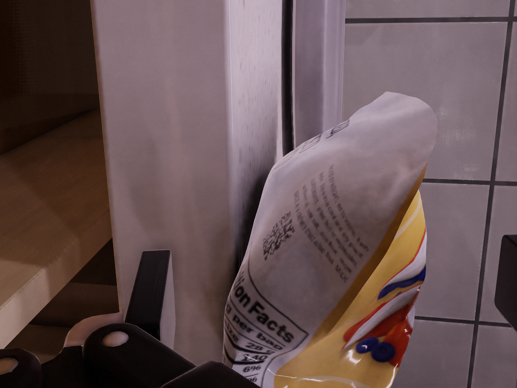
(1) Are my fingertips within 5 inches of the surface at column 240, row 67? (Y/N)
Solution: Y
(2) how far the surface at column 141, row 109 from gripper fingers
(in inches) Tell me briefly.
Solution: About 2.6 inches.
(3) How would you describe where the surface at column 242, row 77 is, relative to the fingers, on all three gripper axes in inches? Tell me briefly.
Solution: That's 0.9 inches left, 1.8 inches up and 0.8 inches forward.
